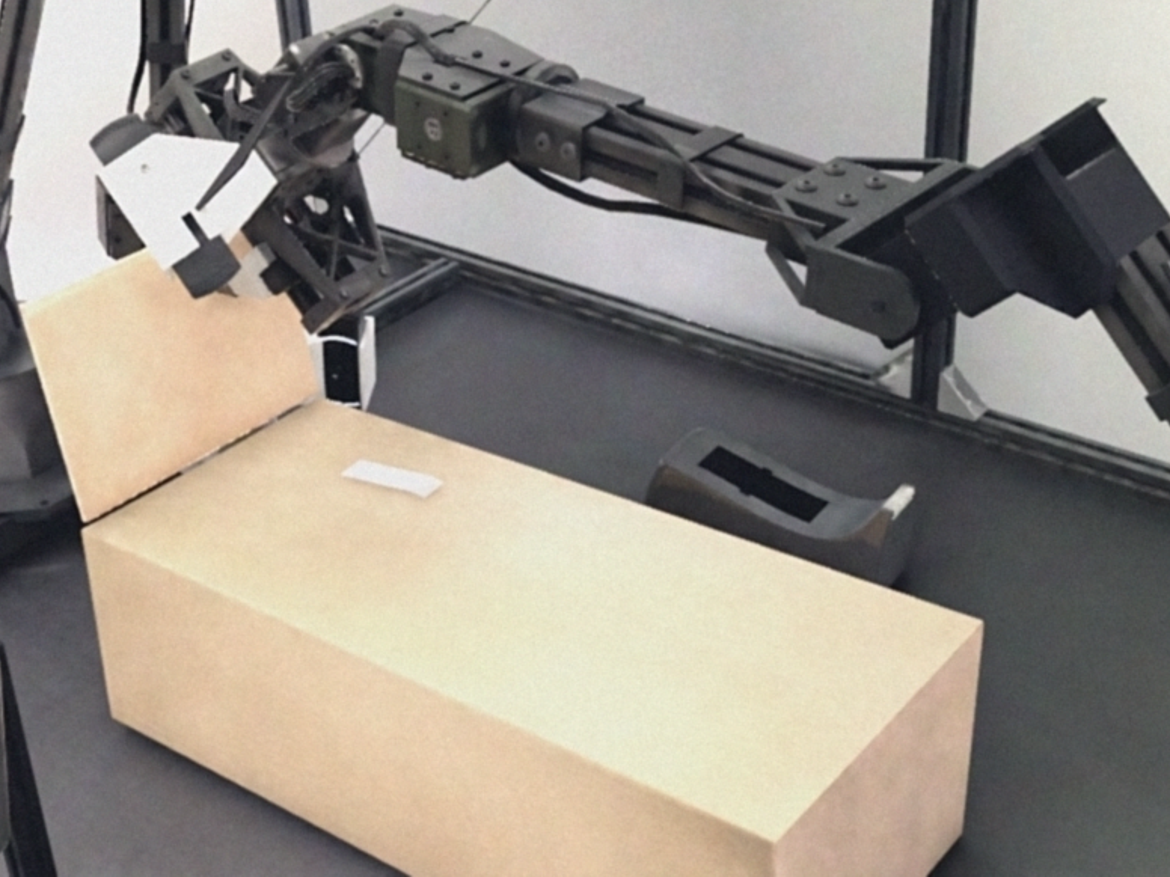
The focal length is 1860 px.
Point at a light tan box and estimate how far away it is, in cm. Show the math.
Location: (439, 650)
Edges: (83, 540), (958, 837)
Span in pixels = sqrt((958 - 83)^2 + (837 - 540)^2) = 924 px
Physical span ≈ 45.7 cm
Depth = focal length * physical span / span in pixels = 1860 * 45.7 / 924 = 92.0 cm
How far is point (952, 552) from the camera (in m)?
1.122
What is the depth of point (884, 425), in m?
1.257
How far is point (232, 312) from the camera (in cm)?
104.4
